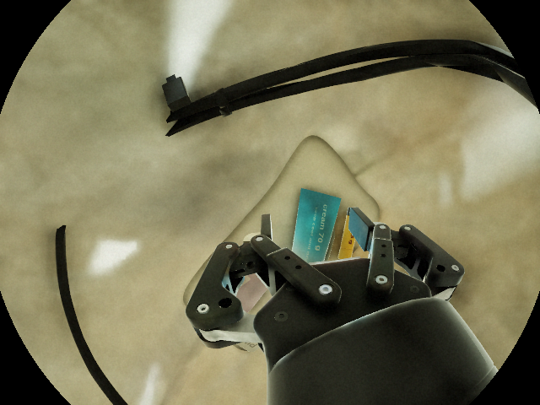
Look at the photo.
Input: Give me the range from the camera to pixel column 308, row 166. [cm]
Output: approximately 22.7 cm
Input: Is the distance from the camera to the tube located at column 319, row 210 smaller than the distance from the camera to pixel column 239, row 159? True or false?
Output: false
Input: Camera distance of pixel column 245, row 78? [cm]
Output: approximately 7.8 cm
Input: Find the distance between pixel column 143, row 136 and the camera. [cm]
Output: approximately 6.1 cm
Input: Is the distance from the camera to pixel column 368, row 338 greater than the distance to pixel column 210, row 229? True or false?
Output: false
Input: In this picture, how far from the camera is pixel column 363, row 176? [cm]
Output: approximately 20.5 cm
